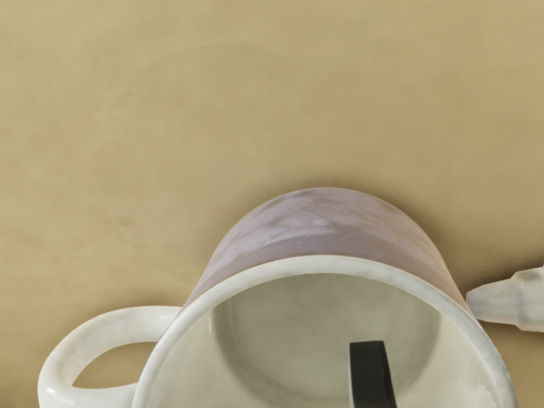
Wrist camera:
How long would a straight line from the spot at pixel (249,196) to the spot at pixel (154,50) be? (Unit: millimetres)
51
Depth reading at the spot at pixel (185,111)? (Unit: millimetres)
243
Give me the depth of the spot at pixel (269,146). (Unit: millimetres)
243
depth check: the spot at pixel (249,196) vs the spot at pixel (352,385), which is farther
spot at pixel (249,196)
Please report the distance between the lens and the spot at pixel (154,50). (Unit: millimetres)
240
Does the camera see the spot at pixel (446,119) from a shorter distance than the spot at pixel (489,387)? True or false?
false
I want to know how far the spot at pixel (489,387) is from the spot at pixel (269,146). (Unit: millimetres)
104
